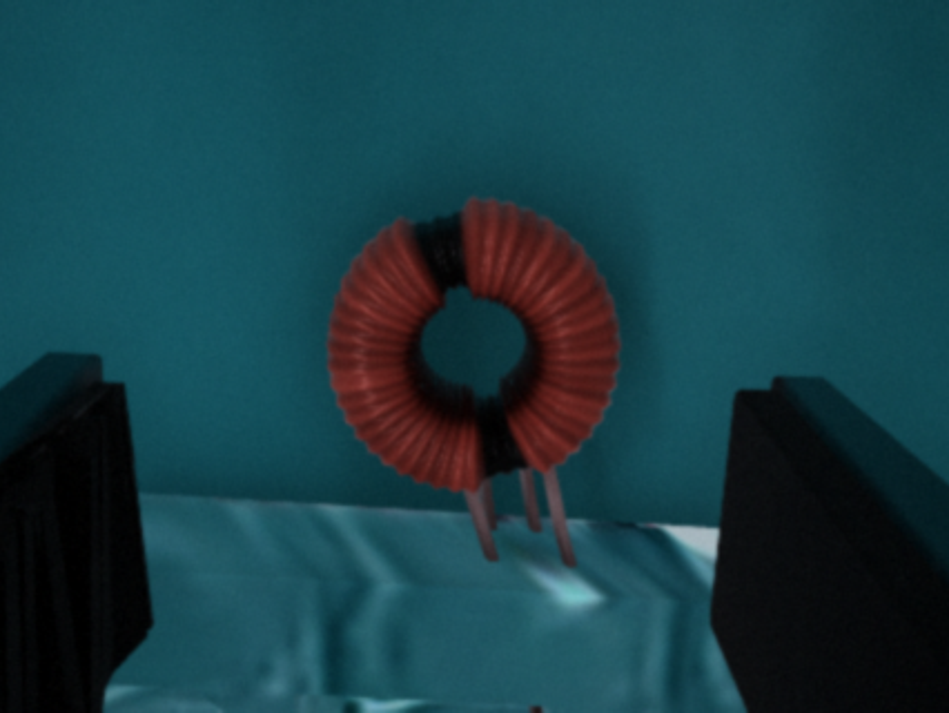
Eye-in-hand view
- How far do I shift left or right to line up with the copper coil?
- Left by 0.6 cm.
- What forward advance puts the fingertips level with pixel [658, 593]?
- ~2.1 cm.
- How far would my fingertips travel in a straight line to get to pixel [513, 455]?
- ~2.5 cm.
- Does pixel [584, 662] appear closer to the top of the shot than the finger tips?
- No.
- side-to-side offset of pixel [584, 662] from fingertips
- Right by 1.4 cm.
